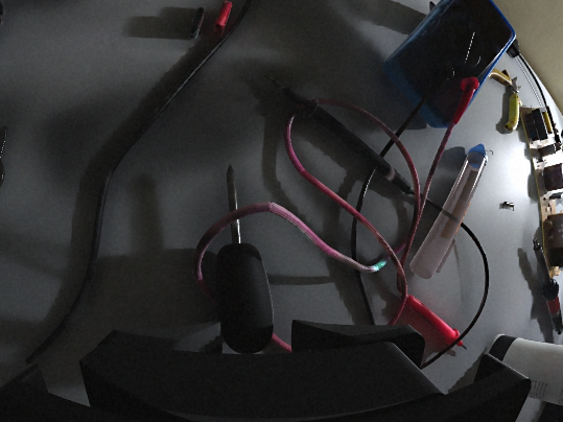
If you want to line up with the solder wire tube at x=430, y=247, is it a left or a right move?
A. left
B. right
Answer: B.
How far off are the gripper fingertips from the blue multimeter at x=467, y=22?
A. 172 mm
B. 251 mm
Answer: B.
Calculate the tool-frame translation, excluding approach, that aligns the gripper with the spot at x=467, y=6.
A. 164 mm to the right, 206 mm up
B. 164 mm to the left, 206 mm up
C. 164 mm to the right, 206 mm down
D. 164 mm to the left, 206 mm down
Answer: A.
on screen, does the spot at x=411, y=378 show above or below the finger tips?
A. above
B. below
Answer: B.
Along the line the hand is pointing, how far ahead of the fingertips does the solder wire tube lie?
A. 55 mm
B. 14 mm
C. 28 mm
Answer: C.
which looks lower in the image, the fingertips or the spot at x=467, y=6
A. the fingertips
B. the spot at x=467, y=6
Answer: A.
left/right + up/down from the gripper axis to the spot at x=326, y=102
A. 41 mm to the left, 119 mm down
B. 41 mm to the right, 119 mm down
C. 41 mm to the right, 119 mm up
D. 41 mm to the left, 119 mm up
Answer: C.
